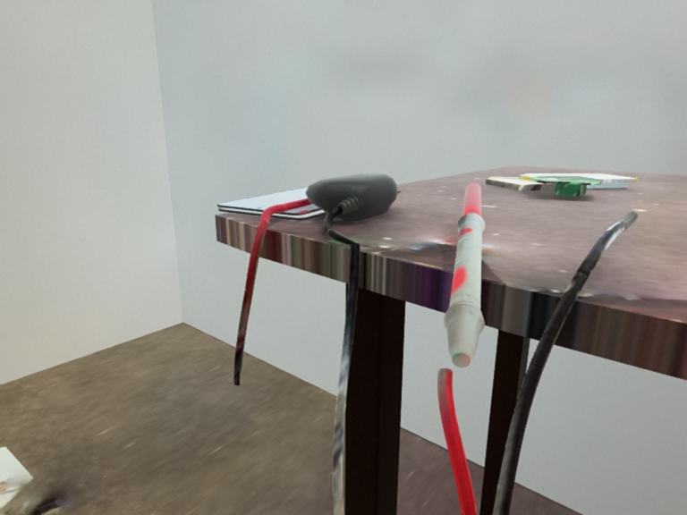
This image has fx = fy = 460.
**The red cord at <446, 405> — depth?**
approx. 12.4 centimeters

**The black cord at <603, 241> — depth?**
approx. 16.6 centimeters

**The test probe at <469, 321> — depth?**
approx. 13.7 centimeters

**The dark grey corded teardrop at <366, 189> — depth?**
approx. 27.9 centimeters

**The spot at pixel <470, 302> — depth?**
approx. 14.5 centimeters

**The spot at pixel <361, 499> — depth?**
approx. 44.7 centimeters

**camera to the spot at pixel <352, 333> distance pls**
approx. 22.3 centimeters

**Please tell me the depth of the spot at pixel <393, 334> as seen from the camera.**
approx. 40.4 centimeters

